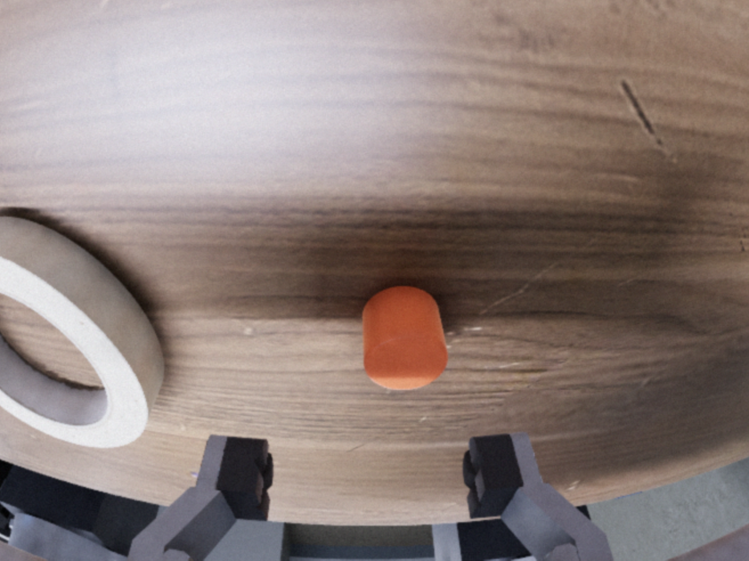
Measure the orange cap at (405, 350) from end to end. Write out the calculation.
Physical size: about 3.5 cm
Opposite edges: (402, 286), (407, 389)
Size in the image = sqrt((407 - 402)^2 + (389 - 286)^2) = 103 px
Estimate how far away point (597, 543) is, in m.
0.069
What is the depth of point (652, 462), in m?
0.231
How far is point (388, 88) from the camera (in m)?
0.113
